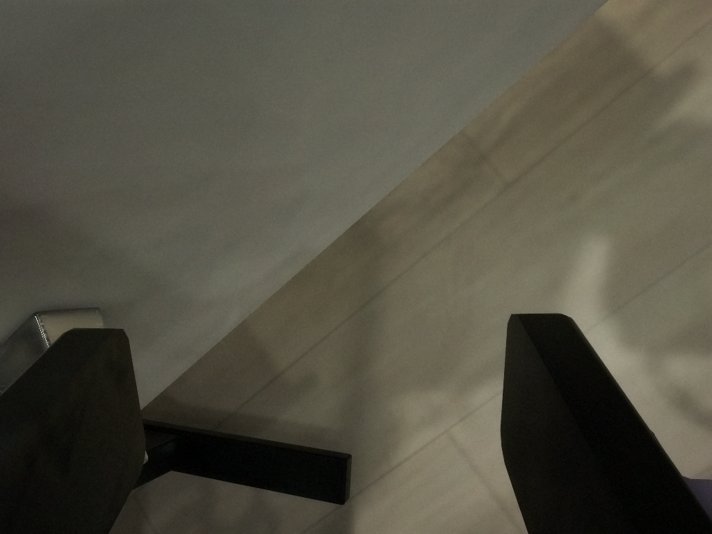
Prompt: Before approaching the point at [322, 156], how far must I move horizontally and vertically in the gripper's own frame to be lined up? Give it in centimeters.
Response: 0.2 centimeters to the left; 2.0 centimeters up.

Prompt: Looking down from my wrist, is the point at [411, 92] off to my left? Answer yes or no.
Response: No.

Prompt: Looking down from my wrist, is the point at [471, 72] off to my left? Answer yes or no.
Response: No.

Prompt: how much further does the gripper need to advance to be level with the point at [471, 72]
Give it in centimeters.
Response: Approx. 6.8 centimeters.

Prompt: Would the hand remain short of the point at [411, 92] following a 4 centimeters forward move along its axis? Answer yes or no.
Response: Yes.

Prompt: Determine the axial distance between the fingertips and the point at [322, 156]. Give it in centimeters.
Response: Approx. 4.9 centimeters.

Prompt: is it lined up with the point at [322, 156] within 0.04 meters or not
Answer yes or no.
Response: Yes.

